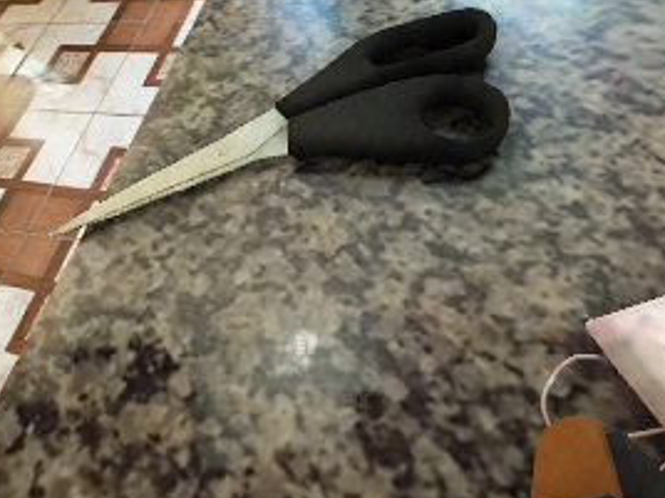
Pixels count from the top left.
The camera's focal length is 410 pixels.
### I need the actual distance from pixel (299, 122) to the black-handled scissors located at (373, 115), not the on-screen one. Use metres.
0.031m

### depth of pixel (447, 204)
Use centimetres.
16.4cm

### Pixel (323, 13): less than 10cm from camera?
no

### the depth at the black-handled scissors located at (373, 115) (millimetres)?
170mm

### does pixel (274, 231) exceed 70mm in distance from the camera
yes

